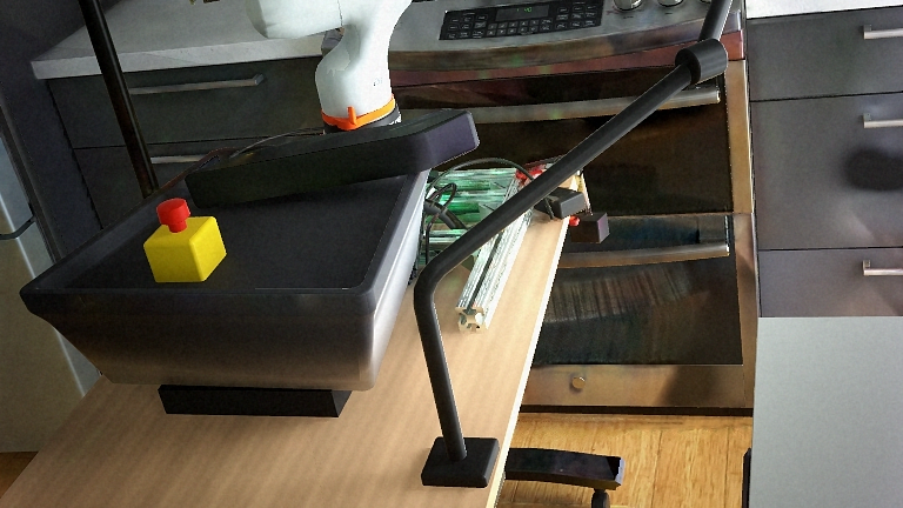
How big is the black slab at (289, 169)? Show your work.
True size ≈ 40.6 cm
Endpoints: (188, 190), (476, 132)
Size in pixels = sqrt((476 - 188)^2 + (190 - 132)^2) = 294 px
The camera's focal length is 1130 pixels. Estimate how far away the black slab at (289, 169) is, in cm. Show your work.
Depth = focal length * true size / size in pixels = 1130 * 40.6 / 294 = 156.0 cm
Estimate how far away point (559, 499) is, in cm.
225.8
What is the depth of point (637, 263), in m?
2.145
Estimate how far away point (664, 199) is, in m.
2.122
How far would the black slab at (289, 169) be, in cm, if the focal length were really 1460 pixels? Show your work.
Depth = focal length * true size / size in pixels = 1460 * 40.6 / 294 = 201.6 cm
